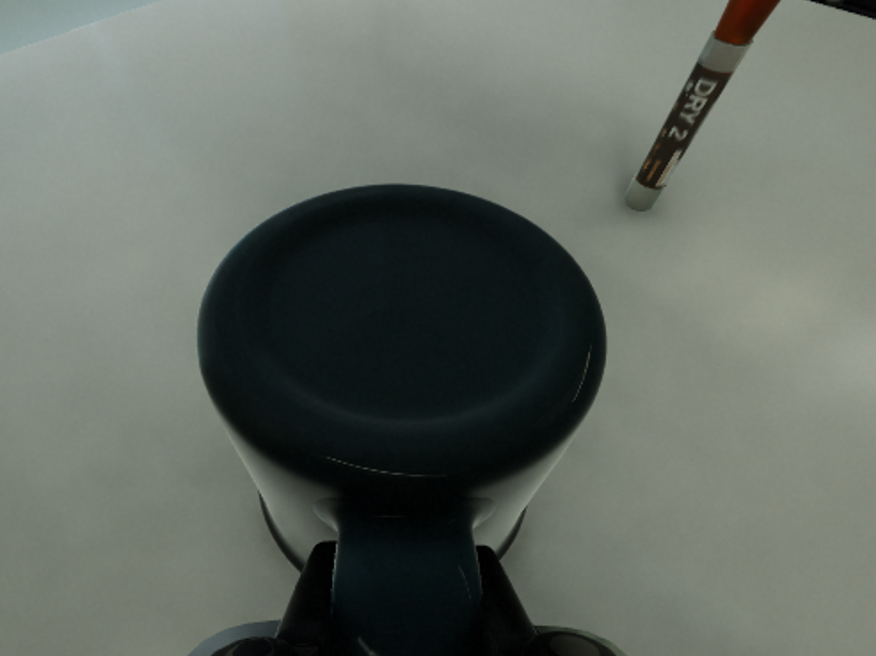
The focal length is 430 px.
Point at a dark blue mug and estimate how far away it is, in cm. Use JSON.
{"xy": [414, 397], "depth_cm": 8.4}
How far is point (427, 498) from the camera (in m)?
0.074
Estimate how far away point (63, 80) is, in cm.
34.3
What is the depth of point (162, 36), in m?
0.383
